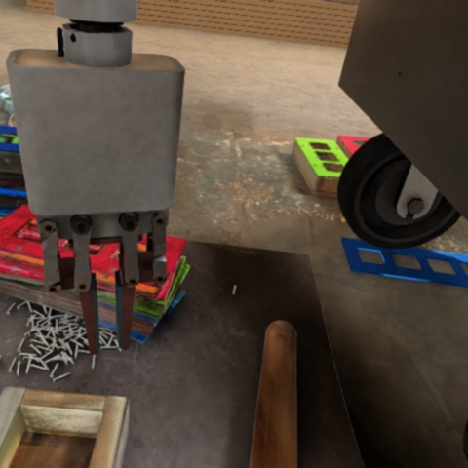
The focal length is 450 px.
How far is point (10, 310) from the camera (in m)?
0.405
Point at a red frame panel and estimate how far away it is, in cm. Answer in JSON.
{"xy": [7, 242], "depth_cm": 41.2}
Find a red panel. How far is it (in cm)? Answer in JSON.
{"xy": [19, 265], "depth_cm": 39.1}
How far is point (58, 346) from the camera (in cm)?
37.4
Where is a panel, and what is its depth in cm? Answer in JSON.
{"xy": [18, 167], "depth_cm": 56.5}
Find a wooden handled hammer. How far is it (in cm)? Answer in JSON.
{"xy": [280, 411], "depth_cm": 31.2}
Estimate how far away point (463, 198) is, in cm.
31.0
